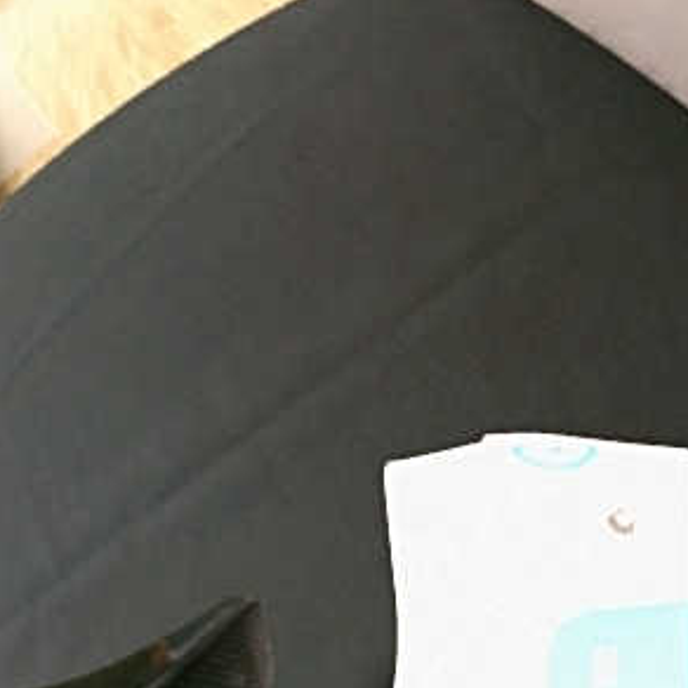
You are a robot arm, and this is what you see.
(1) Camera-to-surface at (43, 316) range?
Solution: 246mm
(2) is the camera less than 100mm away from the surface at (630, 69)
Answer yes or no.
Solution: No
(3) Estimate depth: the surface at (571, 290).
Solution: 178mm
